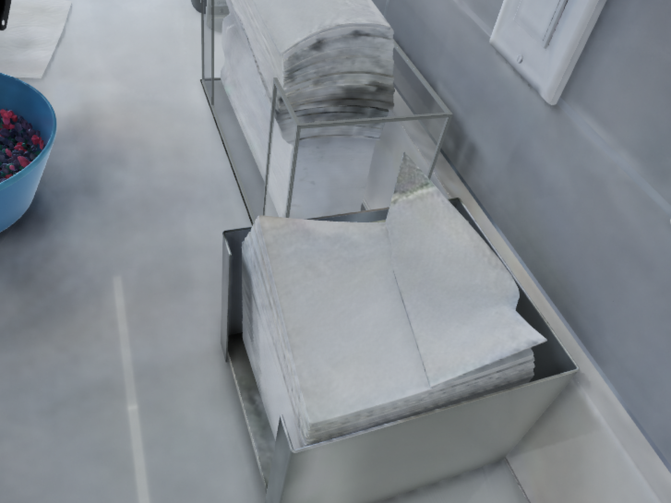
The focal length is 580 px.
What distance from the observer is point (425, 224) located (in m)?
0.345

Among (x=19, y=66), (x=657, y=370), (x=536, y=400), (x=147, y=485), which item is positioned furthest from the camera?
(x=19, y=66)

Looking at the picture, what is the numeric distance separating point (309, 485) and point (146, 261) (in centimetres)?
24.2

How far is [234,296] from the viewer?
38.7cm

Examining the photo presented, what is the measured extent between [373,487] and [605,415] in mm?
133

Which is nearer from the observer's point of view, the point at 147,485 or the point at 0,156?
the point at 147,485

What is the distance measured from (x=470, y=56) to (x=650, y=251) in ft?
0.602

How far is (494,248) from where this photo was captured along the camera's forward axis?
14.37 inches

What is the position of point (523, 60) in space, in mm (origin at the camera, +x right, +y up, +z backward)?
(108, 110, -334)

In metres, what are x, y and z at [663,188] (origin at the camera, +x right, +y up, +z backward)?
(0.151, 0.029, -0.267)

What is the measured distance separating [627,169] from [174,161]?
39.6 centimetres

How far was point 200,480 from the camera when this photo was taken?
0.351m

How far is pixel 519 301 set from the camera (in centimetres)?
34.9

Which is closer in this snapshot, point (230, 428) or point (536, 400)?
point (536, 400)

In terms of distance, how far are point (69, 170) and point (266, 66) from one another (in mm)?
218

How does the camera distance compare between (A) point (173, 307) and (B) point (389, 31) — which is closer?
(B) point (389, 31)

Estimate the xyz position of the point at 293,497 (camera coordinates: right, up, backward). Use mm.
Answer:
(-22, -126, -298)

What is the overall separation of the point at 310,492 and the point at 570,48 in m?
0.266

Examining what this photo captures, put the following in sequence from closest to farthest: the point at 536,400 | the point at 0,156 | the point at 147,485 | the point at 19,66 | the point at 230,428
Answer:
the point at 536,400 → the point at 147,485 → the point at 230,428 → the point at 0,156 → the point at 19,66

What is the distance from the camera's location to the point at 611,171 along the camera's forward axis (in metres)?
0.294

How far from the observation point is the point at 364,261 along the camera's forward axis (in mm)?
328

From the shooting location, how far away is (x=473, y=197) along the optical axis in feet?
1.349

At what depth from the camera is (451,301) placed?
31.3cm
